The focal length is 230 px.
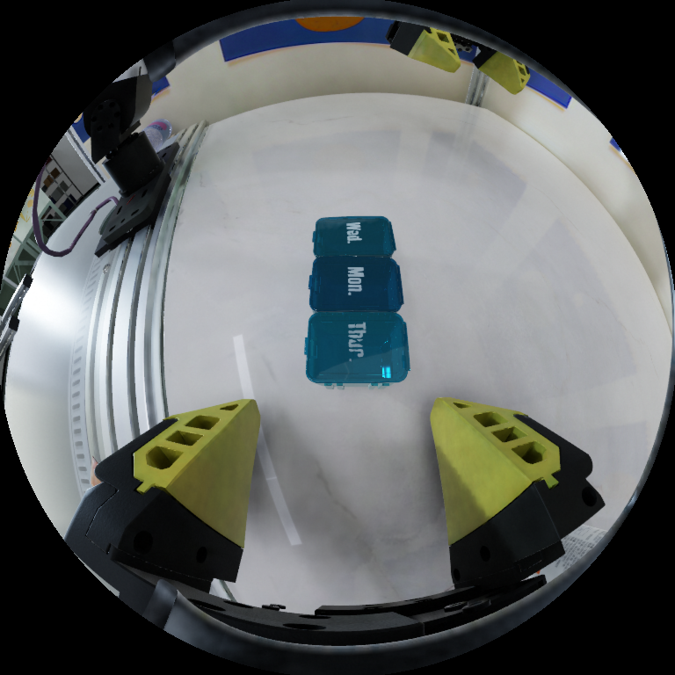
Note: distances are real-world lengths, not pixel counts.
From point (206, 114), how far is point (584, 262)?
70.7 cm

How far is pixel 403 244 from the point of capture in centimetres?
13.9

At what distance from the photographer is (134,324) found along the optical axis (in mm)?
135

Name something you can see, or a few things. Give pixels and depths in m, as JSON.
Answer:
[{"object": "teal pill organizer", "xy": [346, 326], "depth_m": 0.092}]

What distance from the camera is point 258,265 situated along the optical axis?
138 mm

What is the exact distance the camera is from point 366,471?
9.7 centimetres

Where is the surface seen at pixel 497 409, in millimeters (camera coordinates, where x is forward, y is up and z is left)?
(71, -27, -60)

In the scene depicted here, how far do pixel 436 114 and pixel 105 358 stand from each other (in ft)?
1.832

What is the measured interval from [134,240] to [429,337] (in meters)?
0.274

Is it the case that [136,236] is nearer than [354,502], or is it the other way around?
[354,502]

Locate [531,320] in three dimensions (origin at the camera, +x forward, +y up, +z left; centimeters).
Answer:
(11.8, 1.1, -12.9)

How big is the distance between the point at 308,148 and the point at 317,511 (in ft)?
1.004

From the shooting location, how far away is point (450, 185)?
165 millimetres

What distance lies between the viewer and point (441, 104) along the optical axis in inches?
11.58

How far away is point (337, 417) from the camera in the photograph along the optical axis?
4.18 inches

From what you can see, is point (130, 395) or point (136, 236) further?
point (136, 236)

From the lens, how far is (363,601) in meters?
0.068

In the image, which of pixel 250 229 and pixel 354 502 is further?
pixel 250 229
